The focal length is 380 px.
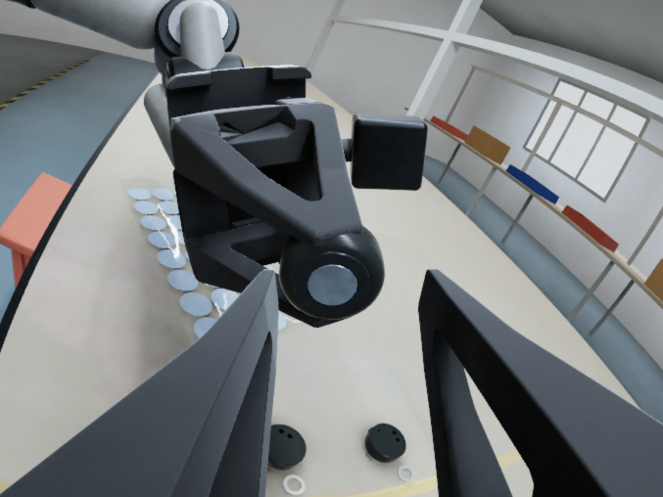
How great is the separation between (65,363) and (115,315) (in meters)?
0.058

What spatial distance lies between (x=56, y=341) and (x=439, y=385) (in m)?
0.239

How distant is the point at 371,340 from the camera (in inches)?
13.76

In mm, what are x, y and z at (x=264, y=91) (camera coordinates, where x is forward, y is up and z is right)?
(161, 72, -30)

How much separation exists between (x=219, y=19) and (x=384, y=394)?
0.320 metres

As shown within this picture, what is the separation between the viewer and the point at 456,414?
0.075 meters

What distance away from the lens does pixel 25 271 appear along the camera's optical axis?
9.12 inches

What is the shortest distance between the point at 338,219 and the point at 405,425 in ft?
0.777

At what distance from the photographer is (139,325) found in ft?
0.807

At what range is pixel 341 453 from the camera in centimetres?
23.0

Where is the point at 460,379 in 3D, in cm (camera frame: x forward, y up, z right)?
(7.9, -3.0, 3.0)

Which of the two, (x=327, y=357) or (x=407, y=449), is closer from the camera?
(x=407, y=449)

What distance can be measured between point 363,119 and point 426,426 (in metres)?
0.240

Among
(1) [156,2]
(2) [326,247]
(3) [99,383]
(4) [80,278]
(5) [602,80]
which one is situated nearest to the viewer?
(2) [326,247]

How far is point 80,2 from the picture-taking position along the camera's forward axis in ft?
0.632

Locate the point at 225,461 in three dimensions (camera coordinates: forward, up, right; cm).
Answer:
(6.9, -4.5, -2.2)

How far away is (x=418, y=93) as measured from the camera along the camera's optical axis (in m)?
1.110

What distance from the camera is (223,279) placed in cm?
13.8

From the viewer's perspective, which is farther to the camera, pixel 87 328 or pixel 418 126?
pixel 87 328

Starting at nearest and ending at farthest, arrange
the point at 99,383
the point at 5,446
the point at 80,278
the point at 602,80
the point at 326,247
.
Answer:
the point at 326,247 < the point at 5,446 < the point at 99,383 < the point at 80,278 < the point at 602,80

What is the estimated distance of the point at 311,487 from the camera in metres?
0.199

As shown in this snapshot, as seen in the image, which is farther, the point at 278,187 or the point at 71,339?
the point at 71,339

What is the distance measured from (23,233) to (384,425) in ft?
2.453
